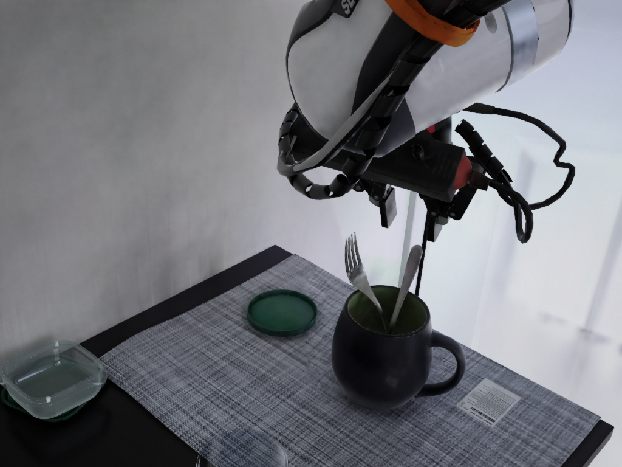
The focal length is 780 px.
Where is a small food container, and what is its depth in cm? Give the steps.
Position in the image: (45, 369)
Edges: (13, 398), (95, 356)
Size in the image = sqrt((95 - 13)^2 + (398 - 356)^2) = 92 px
Physical size: about 9.1 cm
Depth = focal length * physical size / size in the image = 780 * 9.1 / 92 = 77.2 cm
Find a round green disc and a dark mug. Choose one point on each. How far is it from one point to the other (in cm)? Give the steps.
Round green disc: at (268, 318), depth: about 94.2 cm
Dark mug: at (394, 370), depth: about 76.3 cm
Difference across the image: about 13.6 cm
Depth difference = 94.2 - 76.3 = 17.9 cm
Total distance = sqrt(difference across the image^2 + depth difference^2) = sqrt(13.6^2 + 17.9^2) = 22.5 cm
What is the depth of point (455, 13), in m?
0.355
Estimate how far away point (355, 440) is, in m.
0.780
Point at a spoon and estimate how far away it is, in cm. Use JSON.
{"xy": [413, 264], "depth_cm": 81.7}
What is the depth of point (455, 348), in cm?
77.7
